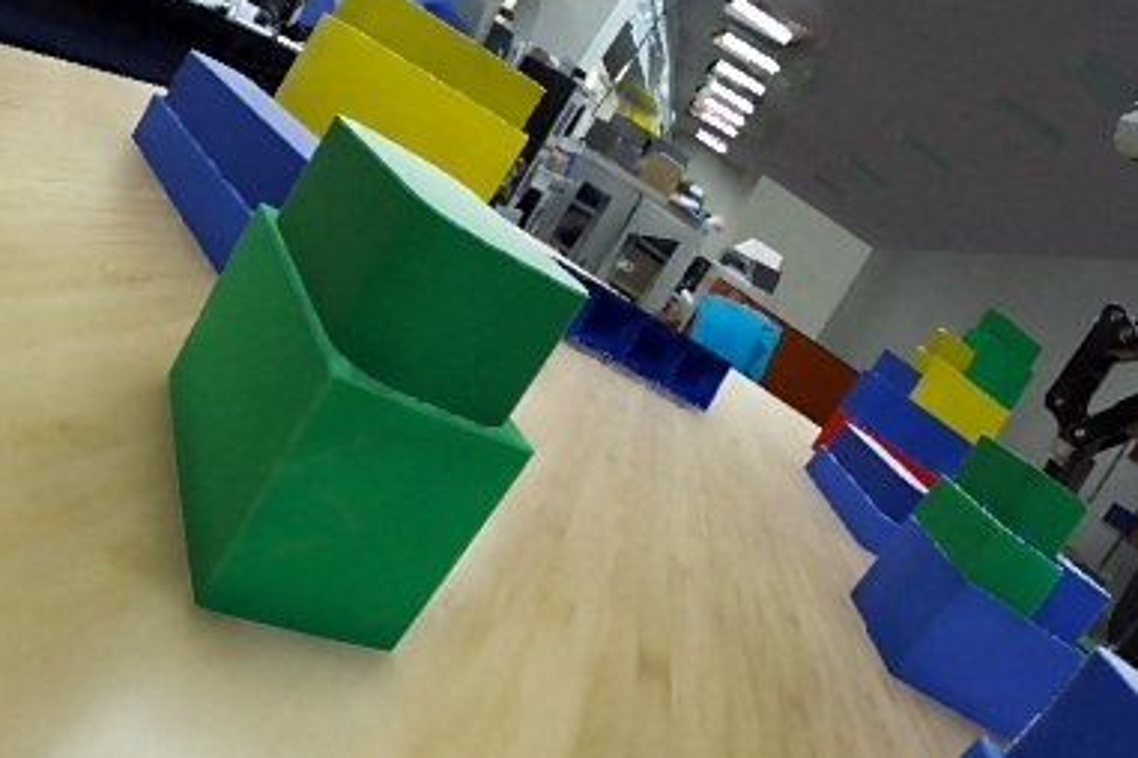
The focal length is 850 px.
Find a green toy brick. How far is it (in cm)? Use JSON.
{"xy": [362, 481], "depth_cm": 9.9}
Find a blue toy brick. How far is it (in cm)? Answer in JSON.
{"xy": [942, 649], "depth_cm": 21.5}
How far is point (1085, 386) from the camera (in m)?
0.326
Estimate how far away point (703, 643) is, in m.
0.175
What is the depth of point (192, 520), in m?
0.110
